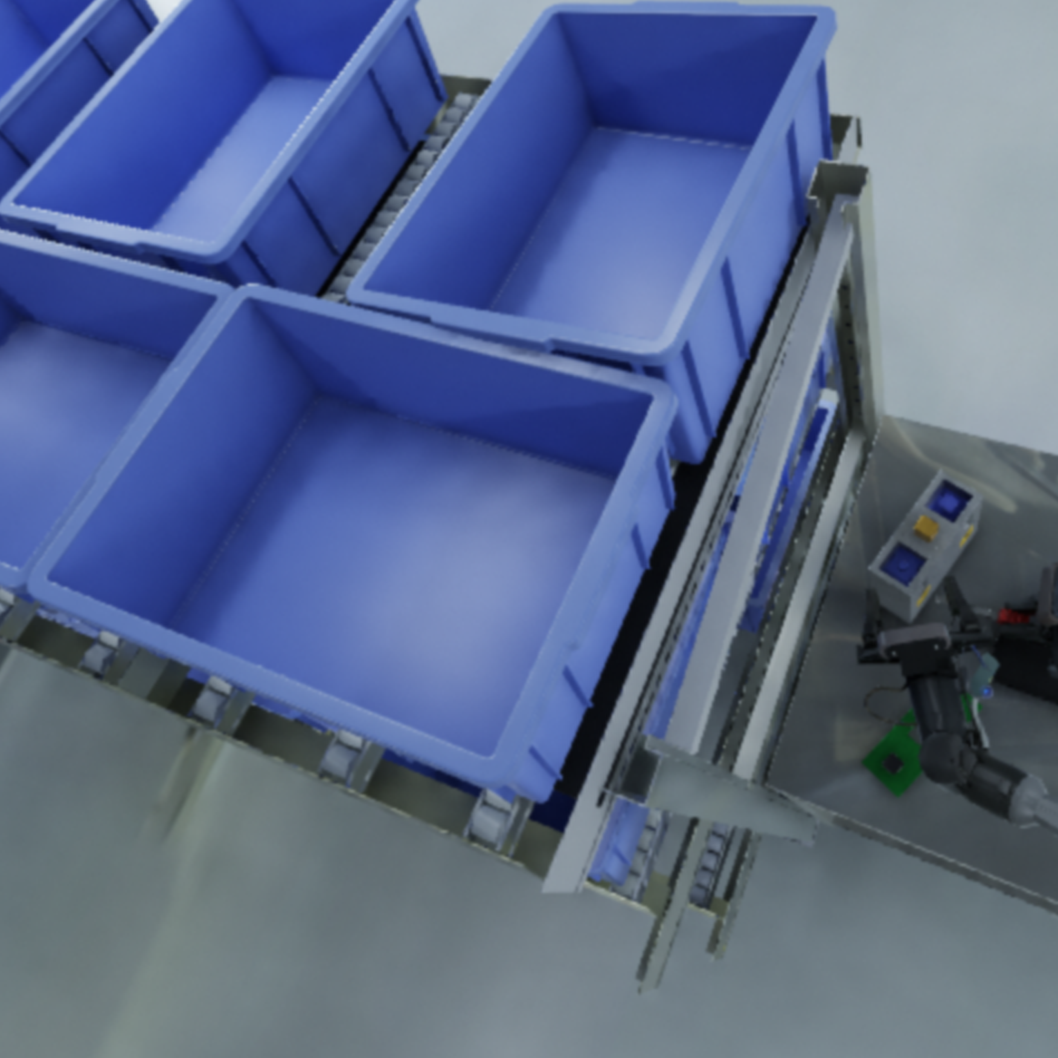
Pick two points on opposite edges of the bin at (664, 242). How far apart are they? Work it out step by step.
Actual span ~ 38.3 cm
Edges: (477, 102), (790, 252)
Span in pixels = sqrt((790 - 477)**2 + (252 - 102)**2) = 347 px
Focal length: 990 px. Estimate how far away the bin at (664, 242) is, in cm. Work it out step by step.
Distance from the camera = focal length * actual span / span in pixels = 990 * 38.3 / 347 = 109.3 cm
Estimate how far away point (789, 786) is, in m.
1.396
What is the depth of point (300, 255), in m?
1.198
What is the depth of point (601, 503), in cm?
98.9
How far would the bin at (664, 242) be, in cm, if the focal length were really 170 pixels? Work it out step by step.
Distance from the camera = focal length * actual span / span in pixels = 170 * 38.3 / 347 = 18.8 cm
